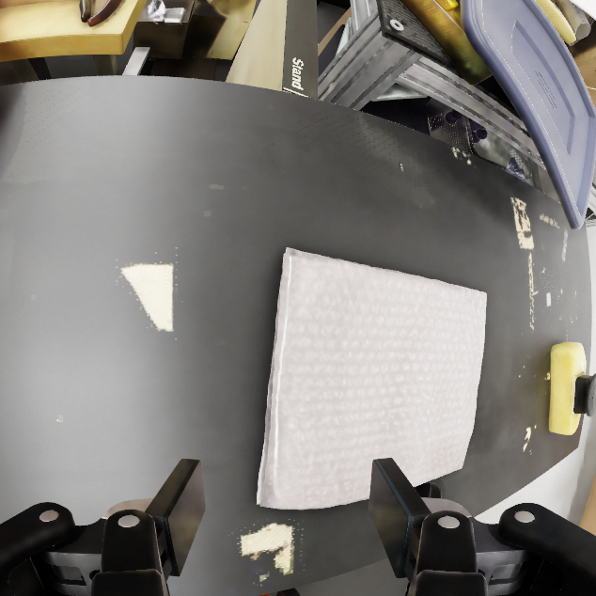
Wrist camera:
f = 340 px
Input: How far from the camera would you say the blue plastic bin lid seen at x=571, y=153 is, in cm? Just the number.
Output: 34.5
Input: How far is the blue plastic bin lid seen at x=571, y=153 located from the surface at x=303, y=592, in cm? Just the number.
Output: 162.8
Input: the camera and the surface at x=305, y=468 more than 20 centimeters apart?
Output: Yes
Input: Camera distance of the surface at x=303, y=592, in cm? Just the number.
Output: 101.4
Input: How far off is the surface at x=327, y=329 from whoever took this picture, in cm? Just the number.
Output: 25.7
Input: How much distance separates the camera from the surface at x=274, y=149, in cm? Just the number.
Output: 27.3
